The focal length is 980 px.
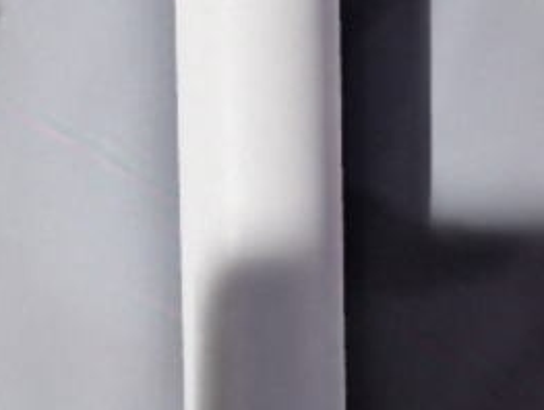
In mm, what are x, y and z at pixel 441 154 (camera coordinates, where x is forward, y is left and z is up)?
(135, -23, 7)

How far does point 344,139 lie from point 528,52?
0.089 feet

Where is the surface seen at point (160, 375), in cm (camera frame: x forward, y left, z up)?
(13.3, 1.5, -2.3)

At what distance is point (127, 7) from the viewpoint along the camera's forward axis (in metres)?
0.13

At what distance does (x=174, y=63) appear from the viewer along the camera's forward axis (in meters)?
0.13

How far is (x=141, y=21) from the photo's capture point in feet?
0.43

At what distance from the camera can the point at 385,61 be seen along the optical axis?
13.4 centimetres

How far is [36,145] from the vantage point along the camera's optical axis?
0.427 ft

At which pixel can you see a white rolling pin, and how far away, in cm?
[232, 81], 11.3 cm

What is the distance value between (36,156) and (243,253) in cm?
3.5

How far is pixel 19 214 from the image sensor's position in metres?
0.13

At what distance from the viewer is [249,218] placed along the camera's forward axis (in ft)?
0.37

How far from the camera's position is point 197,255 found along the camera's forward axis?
0.381 feet

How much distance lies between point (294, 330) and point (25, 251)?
0.04 meters

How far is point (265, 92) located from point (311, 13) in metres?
0.01
